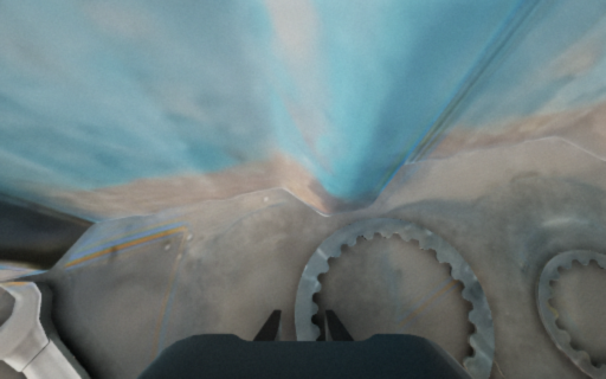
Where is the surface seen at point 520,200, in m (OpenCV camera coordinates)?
(0.156, 0.008, 0.176)

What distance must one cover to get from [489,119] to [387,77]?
12.0 centimetres

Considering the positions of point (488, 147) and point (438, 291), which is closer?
point (438, 291)

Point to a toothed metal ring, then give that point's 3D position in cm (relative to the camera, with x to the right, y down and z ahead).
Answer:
(481, 321), at (10.6, 7.9, 14.6)

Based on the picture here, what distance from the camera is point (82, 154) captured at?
0.107 meters

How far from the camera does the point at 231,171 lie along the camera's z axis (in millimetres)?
144

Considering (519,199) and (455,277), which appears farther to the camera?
(519,199)

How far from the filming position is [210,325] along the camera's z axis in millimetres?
149

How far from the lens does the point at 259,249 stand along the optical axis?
0.165m

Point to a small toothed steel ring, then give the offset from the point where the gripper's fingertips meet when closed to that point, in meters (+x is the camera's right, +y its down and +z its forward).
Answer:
(542, 288), offset (0.149, -0.009, 0.016)

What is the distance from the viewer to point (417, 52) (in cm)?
5.8

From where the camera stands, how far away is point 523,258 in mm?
162

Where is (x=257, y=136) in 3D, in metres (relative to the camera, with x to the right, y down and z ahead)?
(-0.022, -0.026, 0.120)

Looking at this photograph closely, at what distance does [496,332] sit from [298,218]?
0.138m

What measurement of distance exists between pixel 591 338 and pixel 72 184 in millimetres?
304

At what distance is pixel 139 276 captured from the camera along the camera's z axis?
6.28 inches

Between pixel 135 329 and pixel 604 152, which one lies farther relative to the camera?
pixel 604 152

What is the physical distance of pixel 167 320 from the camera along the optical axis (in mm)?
150

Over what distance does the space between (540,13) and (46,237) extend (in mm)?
264
